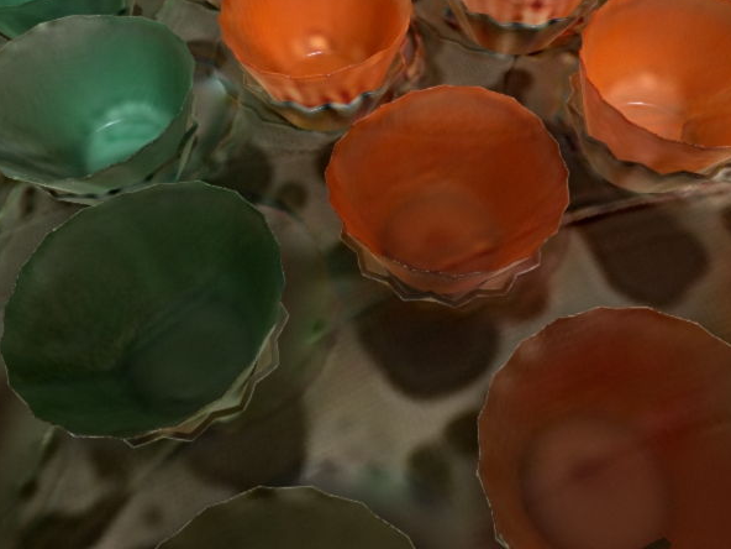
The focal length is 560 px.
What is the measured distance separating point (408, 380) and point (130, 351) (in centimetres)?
5.1

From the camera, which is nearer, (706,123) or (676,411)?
(676,411)

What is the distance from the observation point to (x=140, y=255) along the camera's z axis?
101 millimetres

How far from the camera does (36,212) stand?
0.406 ft

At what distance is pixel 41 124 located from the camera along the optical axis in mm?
122

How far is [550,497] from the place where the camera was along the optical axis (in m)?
0.088

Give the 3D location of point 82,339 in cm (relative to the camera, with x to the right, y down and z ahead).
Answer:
(-4.8, 1.1, 9.5)

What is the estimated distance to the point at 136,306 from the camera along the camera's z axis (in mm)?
104

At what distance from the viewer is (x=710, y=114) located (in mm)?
120

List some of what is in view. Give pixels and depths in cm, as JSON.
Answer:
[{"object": "orange baking cup", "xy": [701, 71], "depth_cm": 12.0}, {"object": "green baking cup", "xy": [98, 94], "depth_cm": 12.9}]

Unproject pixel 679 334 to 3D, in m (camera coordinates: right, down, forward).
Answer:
(0.045, 0.009, 0.080)

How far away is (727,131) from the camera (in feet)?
0.376

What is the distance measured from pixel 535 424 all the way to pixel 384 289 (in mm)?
38

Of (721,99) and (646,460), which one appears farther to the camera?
(721,99)

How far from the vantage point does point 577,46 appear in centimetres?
14.3

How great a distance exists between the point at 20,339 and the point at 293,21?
94 millimetres

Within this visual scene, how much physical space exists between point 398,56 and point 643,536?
0.338 feet
